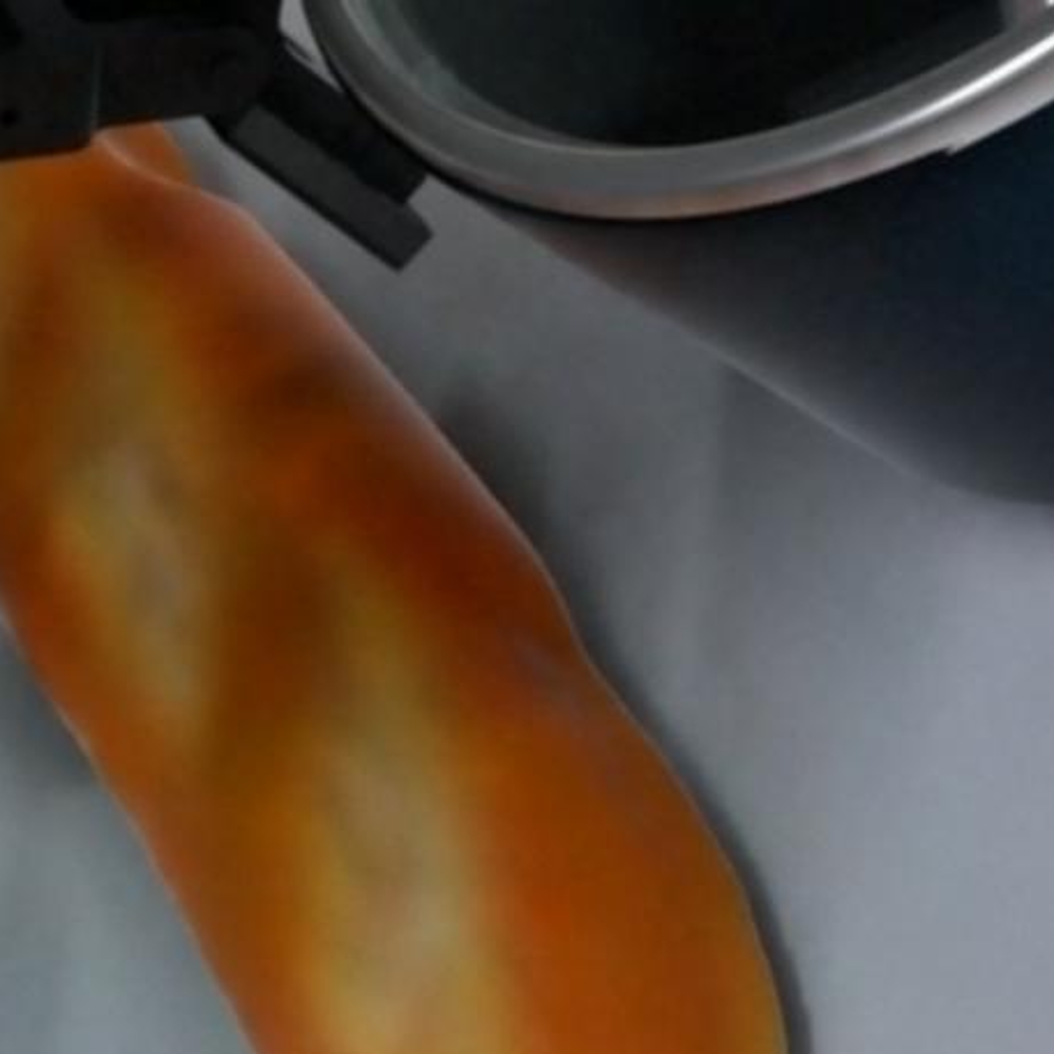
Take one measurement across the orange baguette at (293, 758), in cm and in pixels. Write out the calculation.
True size ≈ 6.1 cm
Endpoints: (147, 851), (557, 591)
Apparent size = √((557 - 147)² + (851 - 591)²) = 485 px
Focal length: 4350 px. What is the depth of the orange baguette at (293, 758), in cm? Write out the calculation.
Depth = focal length × true size / apparent size = 4350 × 6.1 / 485 = 54.7 cm
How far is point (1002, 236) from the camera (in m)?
0.43
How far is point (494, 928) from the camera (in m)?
0.50
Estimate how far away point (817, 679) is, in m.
0.52
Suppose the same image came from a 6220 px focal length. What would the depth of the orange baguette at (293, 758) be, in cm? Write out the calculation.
Depth = focal length × true size / apparent size = 6220 × 6.1 / 485 = 78.2 cm
